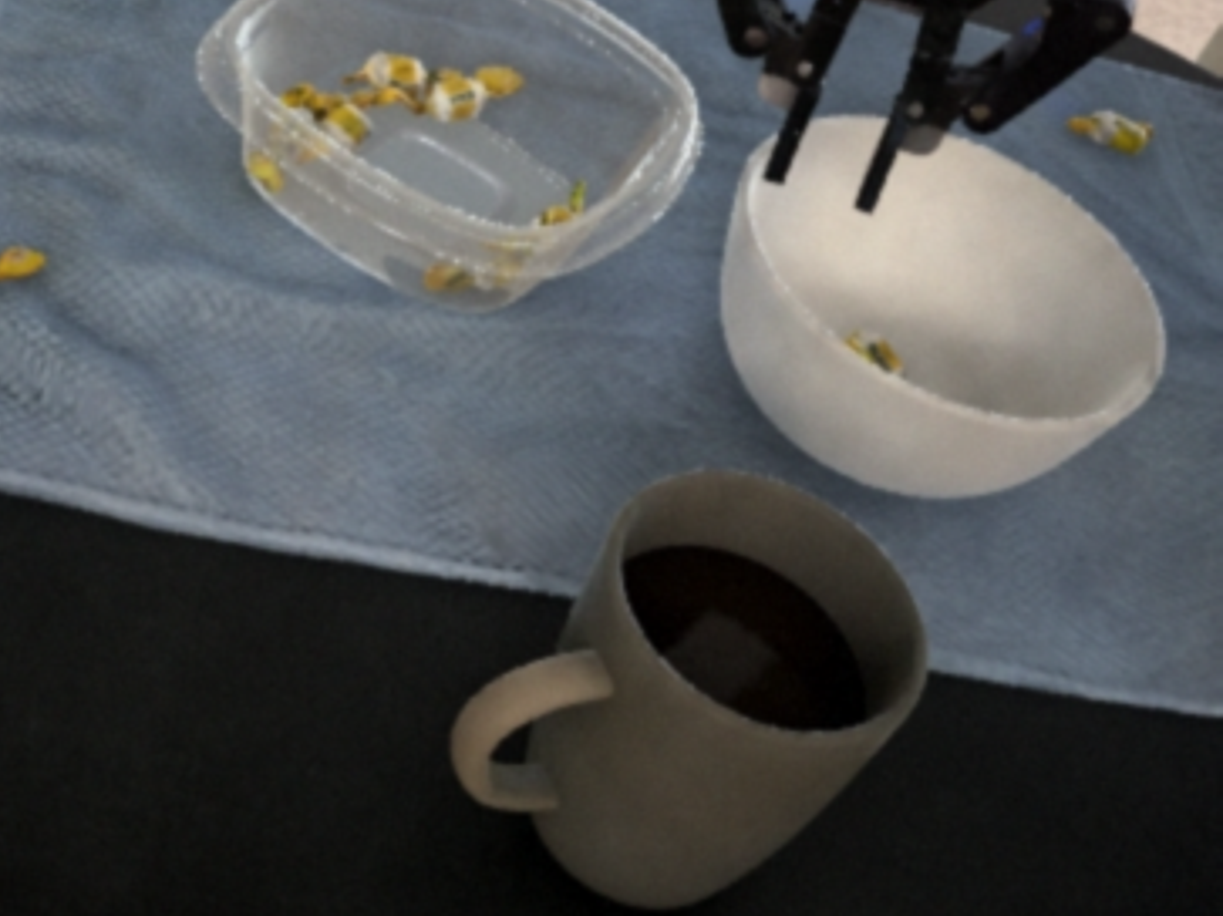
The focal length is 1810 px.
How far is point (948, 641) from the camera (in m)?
0.621
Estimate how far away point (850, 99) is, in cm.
83.8
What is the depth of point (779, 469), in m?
0.652
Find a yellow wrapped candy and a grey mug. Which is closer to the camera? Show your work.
Yellow wrapped candy: at (1126, 133), depth: about 85.7 cm
Grey mug: at (665, 725), depth: about 45.2 cm
Compare the depths: 45.2 < 85.7
Closer to the camera: grey mug
